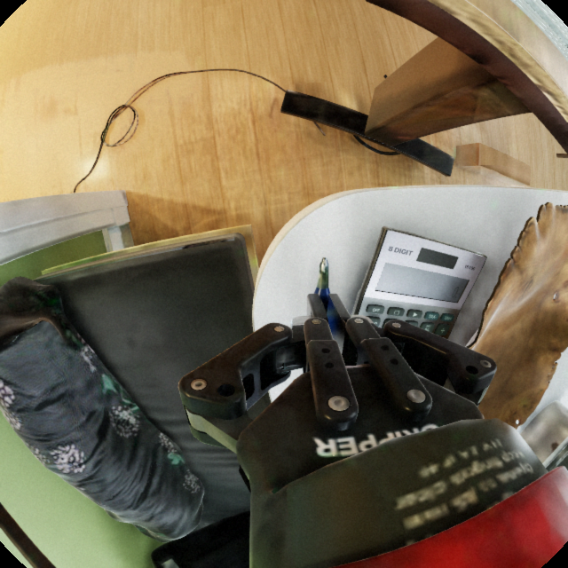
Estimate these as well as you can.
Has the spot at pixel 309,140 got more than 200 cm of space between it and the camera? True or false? false
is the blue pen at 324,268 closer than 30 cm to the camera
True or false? true
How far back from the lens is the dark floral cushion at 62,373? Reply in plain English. The camera sees the dark floral cushion at 62,373 at a depth of 32.0 cm.
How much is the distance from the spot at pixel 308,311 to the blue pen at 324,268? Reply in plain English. A string stretched from the spot at pixel 308,311 to the blue pen at 324,268 would measure 2.8 cm.
